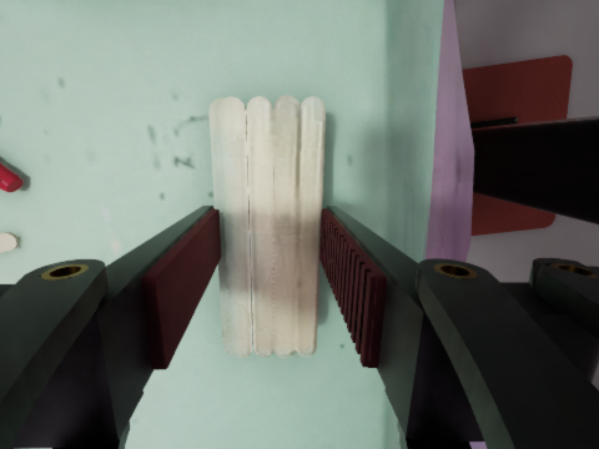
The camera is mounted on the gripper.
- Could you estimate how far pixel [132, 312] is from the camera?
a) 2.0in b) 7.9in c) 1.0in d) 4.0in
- a
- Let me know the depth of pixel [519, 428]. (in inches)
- 0.8in
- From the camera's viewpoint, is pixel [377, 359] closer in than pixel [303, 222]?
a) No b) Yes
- b
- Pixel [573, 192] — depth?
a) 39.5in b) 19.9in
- b
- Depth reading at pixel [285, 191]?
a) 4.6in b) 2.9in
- a
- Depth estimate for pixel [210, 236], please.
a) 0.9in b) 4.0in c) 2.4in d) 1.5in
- b
